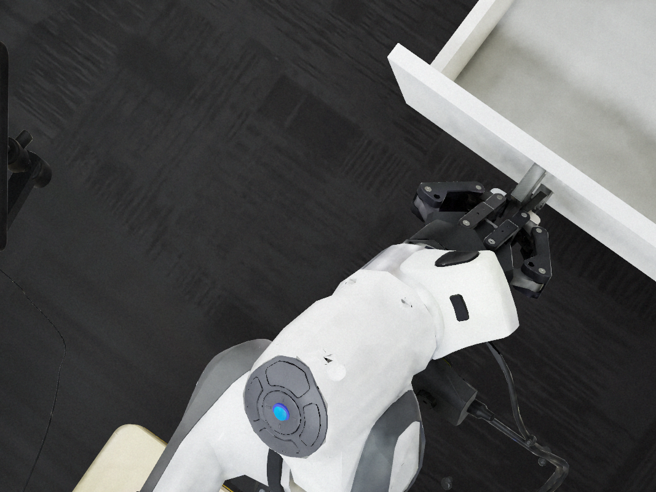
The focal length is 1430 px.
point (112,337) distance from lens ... 2.66 m
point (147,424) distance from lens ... 2.63 m
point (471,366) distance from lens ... 2.56 m
